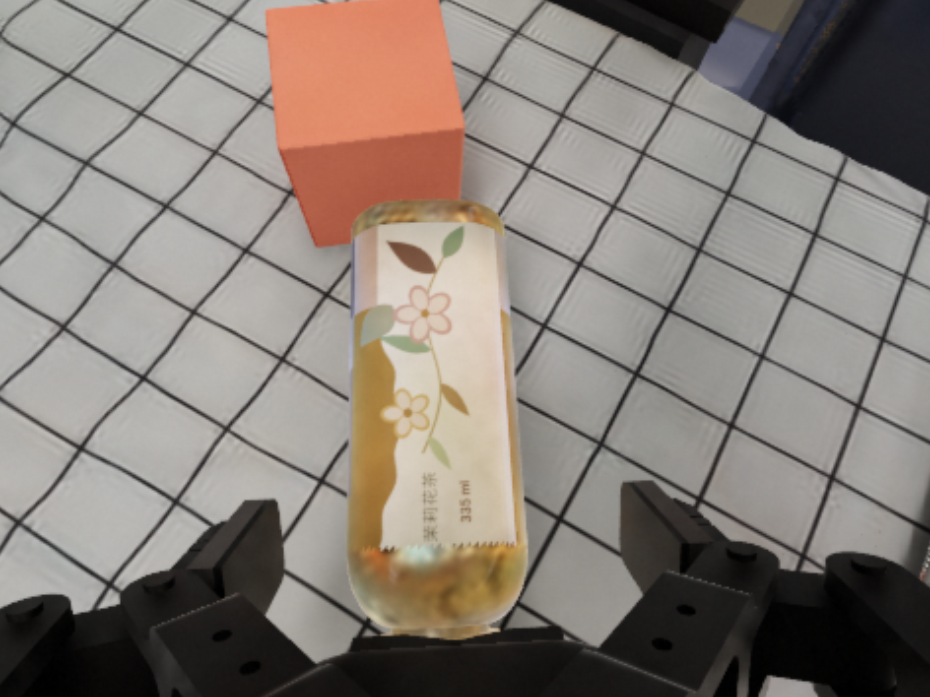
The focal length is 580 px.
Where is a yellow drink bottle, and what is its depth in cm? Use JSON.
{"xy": [408, 445], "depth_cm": 19.0}
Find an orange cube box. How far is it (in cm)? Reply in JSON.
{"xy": [379, 142], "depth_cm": 22.2}
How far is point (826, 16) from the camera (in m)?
0.445
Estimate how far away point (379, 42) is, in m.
0.233
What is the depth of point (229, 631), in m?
0.077
